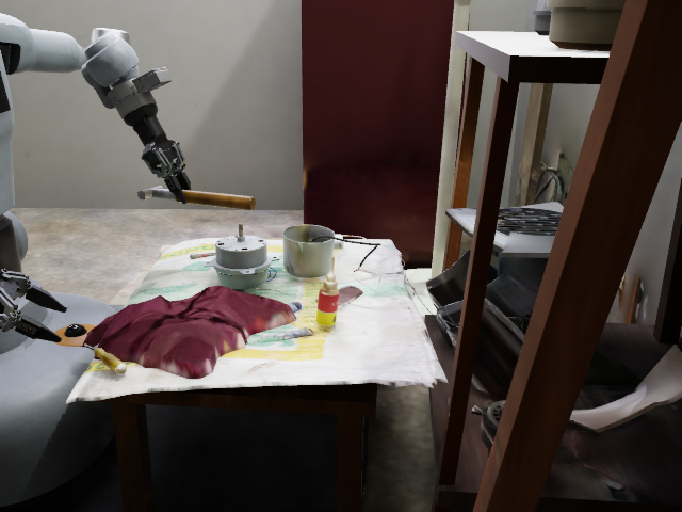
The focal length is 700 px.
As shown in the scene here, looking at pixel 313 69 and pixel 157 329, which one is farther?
pixel 313 69

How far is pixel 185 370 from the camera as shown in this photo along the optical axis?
105.8 cm

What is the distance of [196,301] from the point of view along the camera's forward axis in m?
1.24

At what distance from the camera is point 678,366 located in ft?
4.11

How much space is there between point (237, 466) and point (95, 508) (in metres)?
0.28

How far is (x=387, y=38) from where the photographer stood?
217.6 centimetres

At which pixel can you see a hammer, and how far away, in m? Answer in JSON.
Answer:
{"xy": [221, 201], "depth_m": 1.377}

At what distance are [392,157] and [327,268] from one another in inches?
36.16

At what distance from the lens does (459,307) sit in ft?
4.93

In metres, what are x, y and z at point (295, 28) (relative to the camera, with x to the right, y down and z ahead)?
(-0.182, -0.917, 2.840)

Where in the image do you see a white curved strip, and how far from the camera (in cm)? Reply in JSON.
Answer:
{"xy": [667, 386], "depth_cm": 120.3}

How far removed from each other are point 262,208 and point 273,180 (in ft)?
0.44

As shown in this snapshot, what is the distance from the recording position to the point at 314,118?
2.25m

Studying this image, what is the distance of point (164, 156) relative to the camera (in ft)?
4.51

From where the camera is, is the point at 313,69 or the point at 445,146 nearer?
the point at 445,146

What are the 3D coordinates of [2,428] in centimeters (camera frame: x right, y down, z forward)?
(-55.8, 28.4, 116.2)

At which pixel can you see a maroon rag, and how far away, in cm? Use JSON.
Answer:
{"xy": [146, 339], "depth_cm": 112.8}

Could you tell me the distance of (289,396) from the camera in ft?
3.61

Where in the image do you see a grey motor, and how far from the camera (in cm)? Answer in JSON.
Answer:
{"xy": [233, 250], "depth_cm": 137.0}

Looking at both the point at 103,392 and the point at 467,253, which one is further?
the point at 467,253

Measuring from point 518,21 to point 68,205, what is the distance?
2.04 metres
